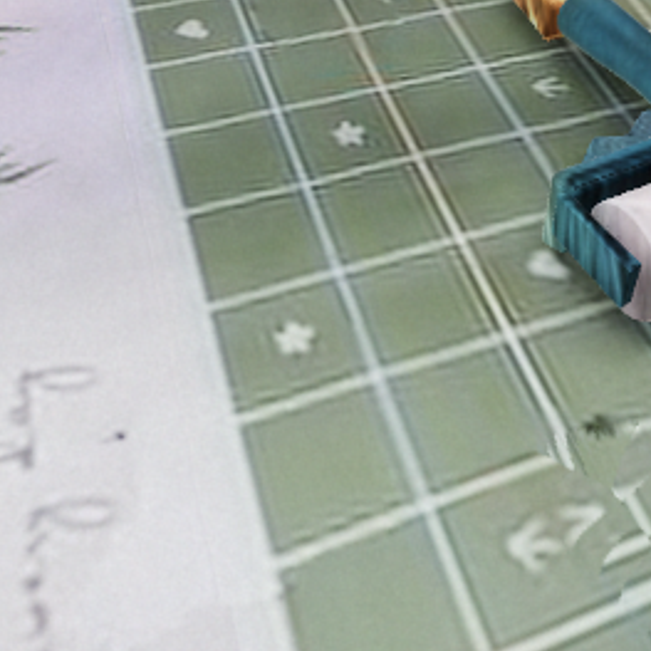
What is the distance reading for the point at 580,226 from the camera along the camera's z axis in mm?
326

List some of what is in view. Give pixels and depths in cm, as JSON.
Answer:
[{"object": "lint roller", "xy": [647, 214], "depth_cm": 30.7}]

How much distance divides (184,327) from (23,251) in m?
0.073

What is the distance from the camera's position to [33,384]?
1.110ft

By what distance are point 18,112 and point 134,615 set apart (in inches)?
8.92

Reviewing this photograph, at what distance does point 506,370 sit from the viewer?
331mm

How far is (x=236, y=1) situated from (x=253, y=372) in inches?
8.60

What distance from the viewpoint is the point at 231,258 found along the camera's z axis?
366mm

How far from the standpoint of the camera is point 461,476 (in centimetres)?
31.0

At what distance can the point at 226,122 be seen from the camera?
0.410 m

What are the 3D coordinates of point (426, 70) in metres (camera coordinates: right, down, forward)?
(0.047, -0.119, 0.427)

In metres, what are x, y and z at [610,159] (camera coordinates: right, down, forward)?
(0.105, -0.060, 0.336)

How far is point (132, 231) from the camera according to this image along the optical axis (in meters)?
0.376

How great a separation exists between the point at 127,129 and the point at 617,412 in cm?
23.3

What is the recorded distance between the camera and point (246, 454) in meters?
0.319

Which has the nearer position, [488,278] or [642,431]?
[642,431]
